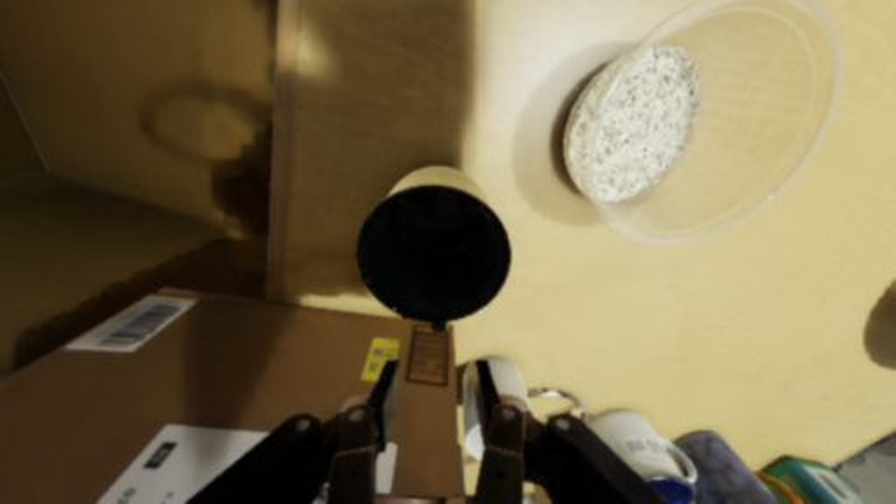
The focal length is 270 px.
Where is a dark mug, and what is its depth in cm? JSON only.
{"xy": [448, 273], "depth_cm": 25.1}
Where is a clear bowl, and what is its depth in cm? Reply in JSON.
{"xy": [777, 65], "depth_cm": 16.3}
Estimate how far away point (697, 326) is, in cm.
32.1
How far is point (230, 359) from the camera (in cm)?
23.2
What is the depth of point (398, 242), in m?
0.260
